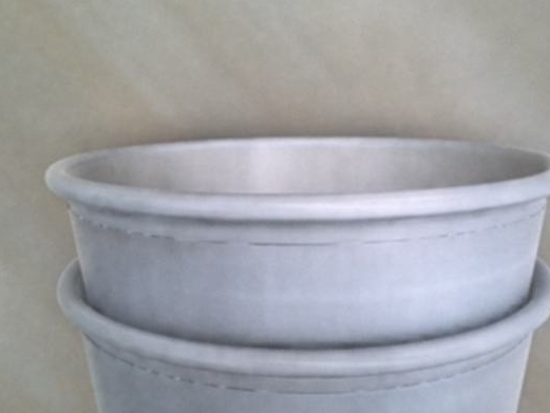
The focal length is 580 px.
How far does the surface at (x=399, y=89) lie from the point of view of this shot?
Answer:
151 mm
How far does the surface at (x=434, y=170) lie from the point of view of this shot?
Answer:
134 mm
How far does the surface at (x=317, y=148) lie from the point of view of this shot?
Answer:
148 mm
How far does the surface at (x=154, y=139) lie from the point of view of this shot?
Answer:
155 mm
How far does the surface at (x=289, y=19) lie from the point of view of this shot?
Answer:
151 mm
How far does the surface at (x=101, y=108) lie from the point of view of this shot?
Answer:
155 mm
